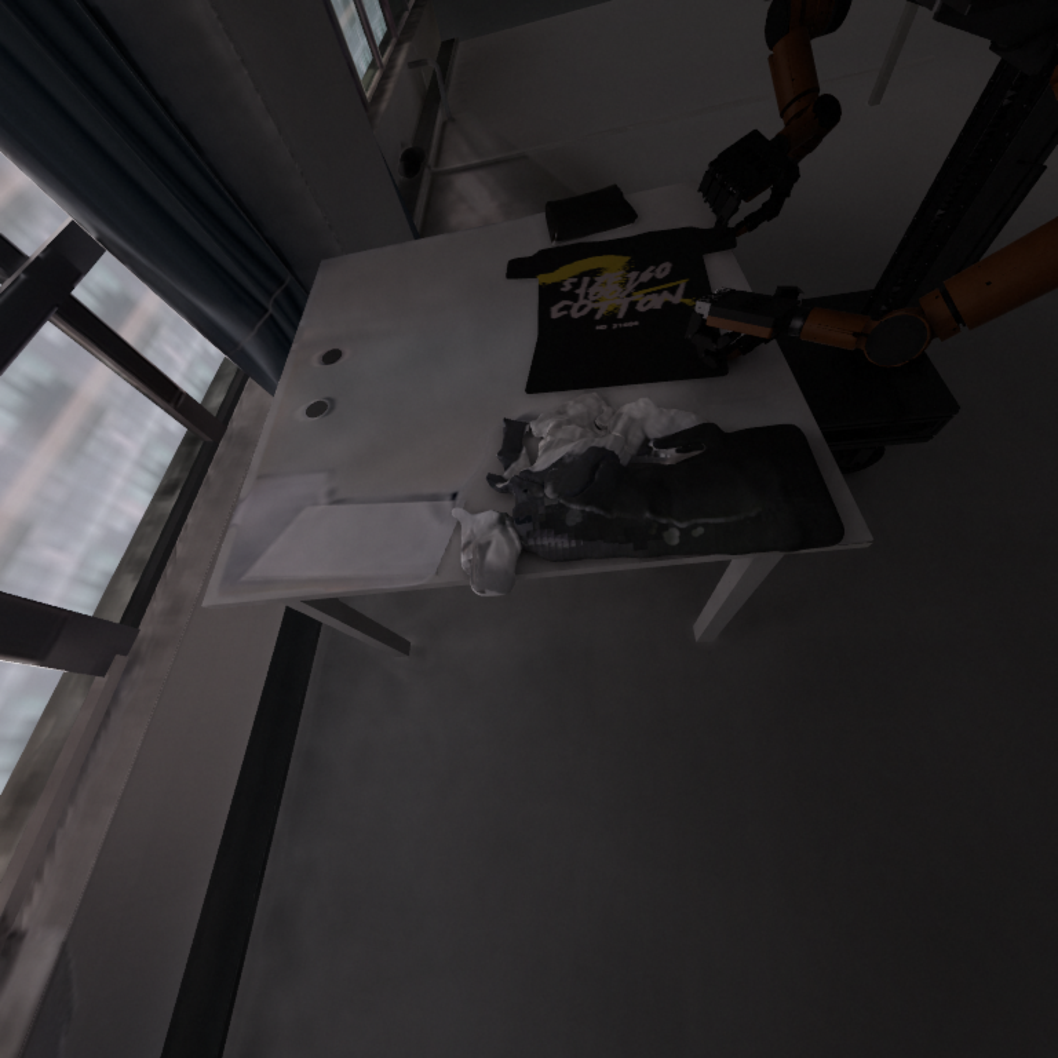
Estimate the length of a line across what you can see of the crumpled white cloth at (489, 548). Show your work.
Physical size ≈ 10.6 cm
Edge pixels: (461, 554), (520, 543)
Apparent size = √((520 - 461)² + (554 - 543)²) = 60 px
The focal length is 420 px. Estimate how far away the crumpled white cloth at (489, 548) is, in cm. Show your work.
Depth = focal length · physical size / apparent size = 420 · 10.6 / 60 = 74.2 cm
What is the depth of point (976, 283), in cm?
59.7
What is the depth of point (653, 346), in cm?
95.5
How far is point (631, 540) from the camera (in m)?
0.716
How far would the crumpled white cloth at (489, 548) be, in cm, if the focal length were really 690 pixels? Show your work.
Depth = focal length · physical size / apparent size = 690 · 10.6 / 60 = 121.9 cm
